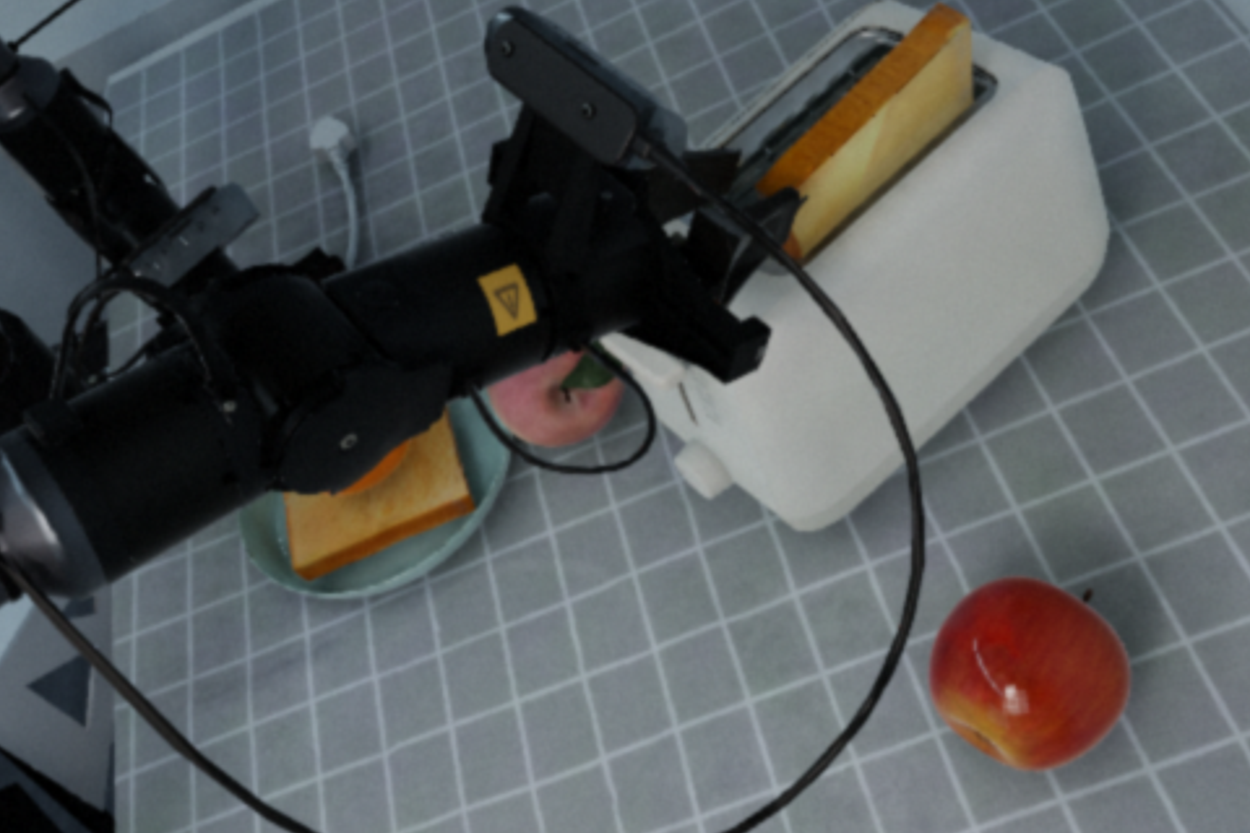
1. teleop here, will the red apple at column 1053, row 672 fit between the pads at 100 mm open? Write 1 for yes and 0 for no.
1
2. What's the depth to the red apple at column 1053, row 672, in mm?
588 mm
